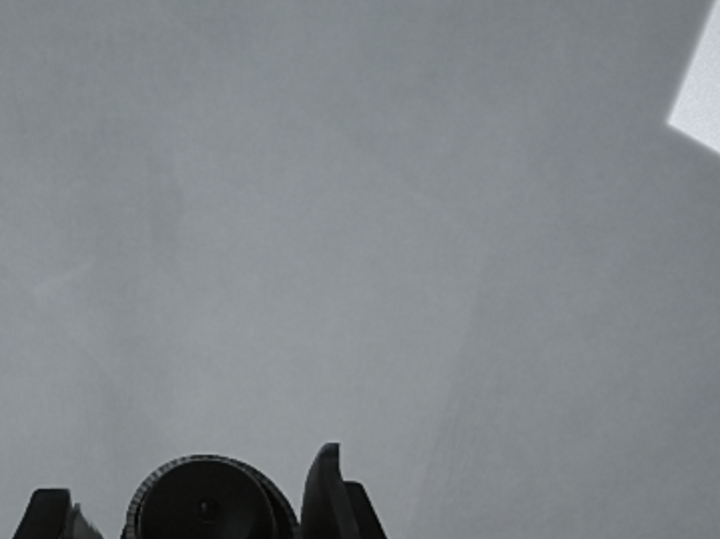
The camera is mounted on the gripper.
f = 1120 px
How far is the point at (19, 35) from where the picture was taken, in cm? 16.8 cm
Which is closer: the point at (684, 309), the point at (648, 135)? the point at (648, 135)
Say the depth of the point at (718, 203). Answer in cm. 23.2 cm
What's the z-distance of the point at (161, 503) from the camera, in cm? 11.3 cm
